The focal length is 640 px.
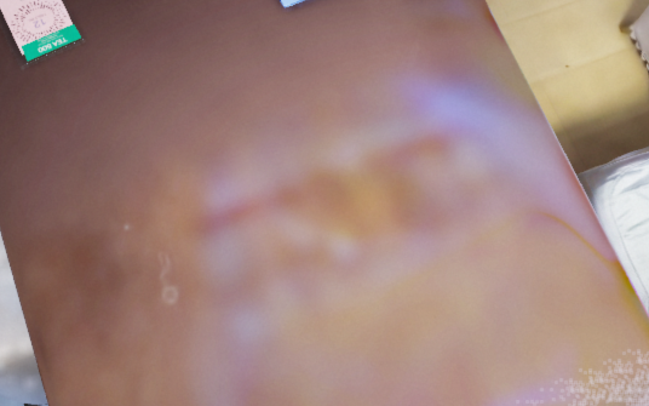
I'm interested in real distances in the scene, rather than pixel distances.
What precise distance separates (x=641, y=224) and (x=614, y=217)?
56 millimetres

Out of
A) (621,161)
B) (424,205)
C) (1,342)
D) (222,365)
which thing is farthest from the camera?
(621,161)

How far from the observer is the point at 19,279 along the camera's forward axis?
2.931ft

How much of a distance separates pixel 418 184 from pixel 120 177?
432 mm

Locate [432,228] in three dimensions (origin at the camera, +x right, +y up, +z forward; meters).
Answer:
(0.159, -0.037, 0.937)

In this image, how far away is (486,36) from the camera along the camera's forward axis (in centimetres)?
102.1

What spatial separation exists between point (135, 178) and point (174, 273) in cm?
15.0

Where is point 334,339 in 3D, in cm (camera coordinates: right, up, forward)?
(1.5, -18.8, 89.1)

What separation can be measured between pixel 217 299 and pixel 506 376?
0.415 metres

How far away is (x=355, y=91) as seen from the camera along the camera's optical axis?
986mm

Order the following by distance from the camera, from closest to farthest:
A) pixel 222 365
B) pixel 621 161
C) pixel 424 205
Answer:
pixel 222 365
pixel 424 205
pixel 621 161

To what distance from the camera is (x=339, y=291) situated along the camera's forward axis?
908 mm

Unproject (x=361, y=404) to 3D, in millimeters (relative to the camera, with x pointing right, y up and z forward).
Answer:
(50, -270, 872)

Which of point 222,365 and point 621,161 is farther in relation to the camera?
point 621,161

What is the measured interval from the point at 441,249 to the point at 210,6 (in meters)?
0.520

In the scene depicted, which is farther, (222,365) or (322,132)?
(322,132)

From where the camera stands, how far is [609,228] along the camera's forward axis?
4.200 ft

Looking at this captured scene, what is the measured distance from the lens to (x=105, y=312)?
2.912 feet

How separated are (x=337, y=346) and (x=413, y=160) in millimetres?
294

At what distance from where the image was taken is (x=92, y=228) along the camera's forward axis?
3.002 ft

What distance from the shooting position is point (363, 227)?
0.933 metres

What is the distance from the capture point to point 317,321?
89.7 centimetres

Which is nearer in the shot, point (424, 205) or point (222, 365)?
point (222, 365)
